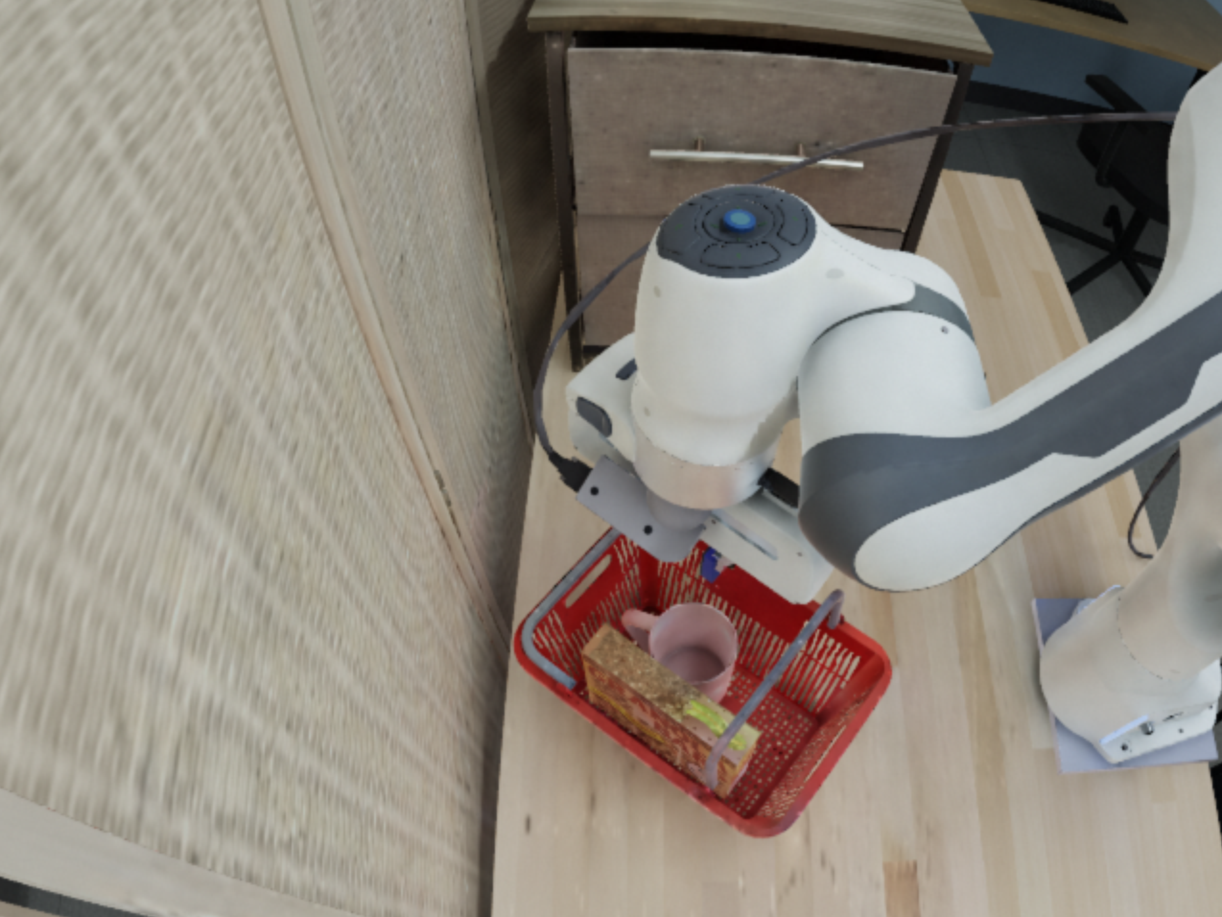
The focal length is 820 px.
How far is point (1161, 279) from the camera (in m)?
0.28
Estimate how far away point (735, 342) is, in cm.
35.3
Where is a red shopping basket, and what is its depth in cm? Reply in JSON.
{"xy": [777, 620], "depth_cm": 73.3}
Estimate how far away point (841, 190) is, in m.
0.75
